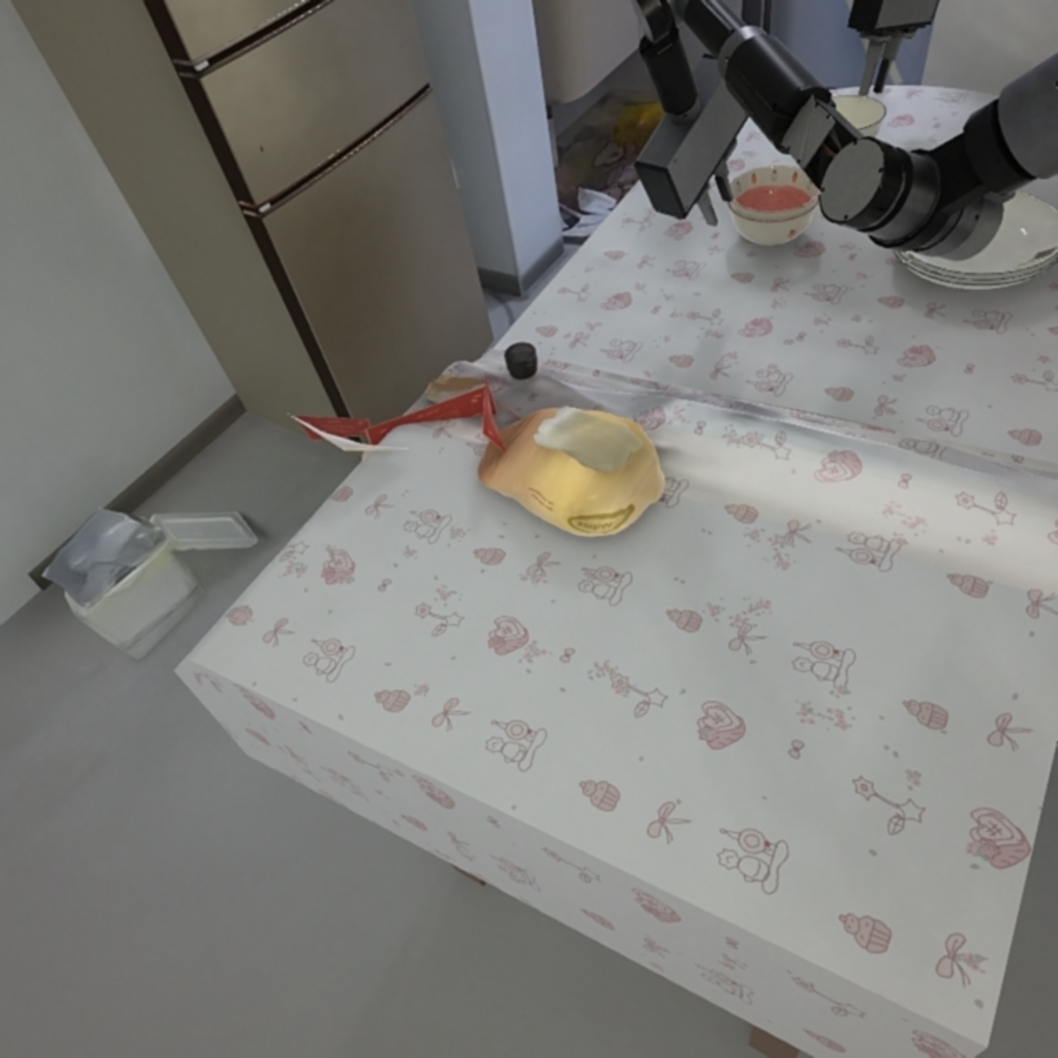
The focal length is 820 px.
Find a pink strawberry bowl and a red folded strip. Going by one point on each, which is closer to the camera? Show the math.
Pink strawberry bowl: at (770, 237), depth ≈ 113.9 cm
Red folded strip: at (463, 402), depth ≈ 91.7 cm
Compare the depths: 91.7 < 113.9
Closer to the camera: red folded strip
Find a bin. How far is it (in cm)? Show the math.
Location: (145, 583)
Edges: (78, 529), (174, 625)
Size in pixels = sqrt((174 - 78)^2 + (625 - 529)^2) = 136 px
True size ≈ 29.5 cm
Depth = focal length * true size / size in pixels = 820 * 29.5 / 136 = 177.9 cm
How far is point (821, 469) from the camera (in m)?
0.780
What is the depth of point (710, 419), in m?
0.832
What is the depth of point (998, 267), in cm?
102.9
